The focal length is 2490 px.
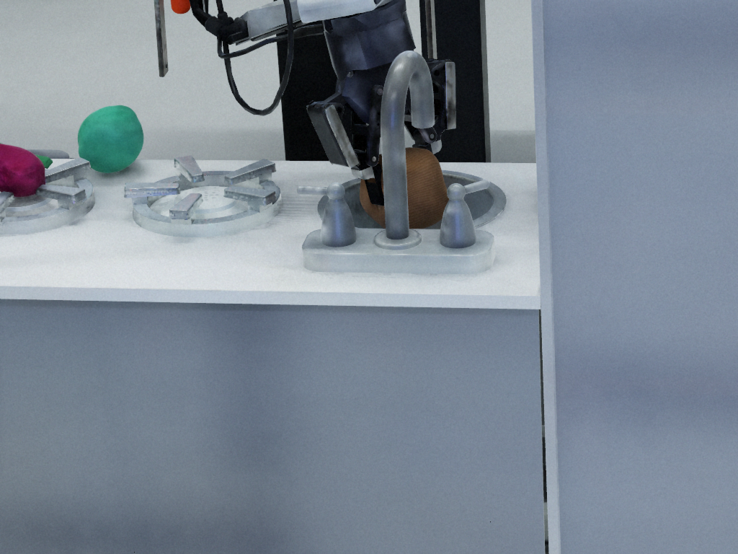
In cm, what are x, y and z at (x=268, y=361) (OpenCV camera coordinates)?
(-8.3, 6.9, 205.2)

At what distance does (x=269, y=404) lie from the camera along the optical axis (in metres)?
2.067

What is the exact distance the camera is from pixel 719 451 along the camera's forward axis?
6.638 feet

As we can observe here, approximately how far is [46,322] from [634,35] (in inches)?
21.61

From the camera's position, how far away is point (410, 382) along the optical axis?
2.038m

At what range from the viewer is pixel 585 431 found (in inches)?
80.11

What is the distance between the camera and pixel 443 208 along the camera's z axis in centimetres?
216.8

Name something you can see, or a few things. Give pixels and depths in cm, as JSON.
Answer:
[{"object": "tap spout", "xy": [416, 77], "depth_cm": 206.6}, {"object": "green ball", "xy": [104, 146], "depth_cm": 225.9}, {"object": "tap handle", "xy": [460, 226], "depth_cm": 203.2}]

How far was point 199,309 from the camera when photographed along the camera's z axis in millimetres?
2044

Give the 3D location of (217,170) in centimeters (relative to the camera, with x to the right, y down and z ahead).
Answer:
(-13.9, -9.8, 228.4)

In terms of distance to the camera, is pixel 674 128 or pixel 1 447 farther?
pixel 1 447

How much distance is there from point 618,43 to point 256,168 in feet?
1.412

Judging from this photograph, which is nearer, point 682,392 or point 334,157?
point 682,392

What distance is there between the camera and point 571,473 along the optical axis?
6.733ft

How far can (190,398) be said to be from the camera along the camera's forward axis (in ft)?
6.816

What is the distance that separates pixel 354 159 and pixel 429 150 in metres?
0.080

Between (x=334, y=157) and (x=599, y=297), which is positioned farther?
(x=334, y=157)

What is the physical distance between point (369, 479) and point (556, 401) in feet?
0.573
